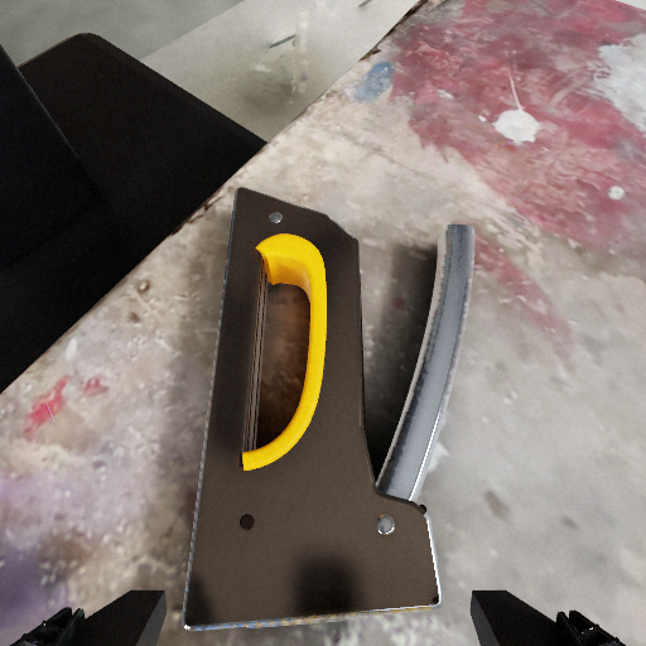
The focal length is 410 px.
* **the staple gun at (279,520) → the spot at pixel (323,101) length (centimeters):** 23.0
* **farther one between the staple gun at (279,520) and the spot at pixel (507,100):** spot at pixel (507,100)
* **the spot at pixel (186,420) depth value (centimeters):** 17.0
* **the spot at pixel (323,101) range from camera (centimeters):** 25.1
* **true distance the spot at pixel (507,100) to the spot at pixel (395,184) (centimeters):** 9.8
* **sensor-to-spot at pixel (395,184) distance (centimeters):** 22.3
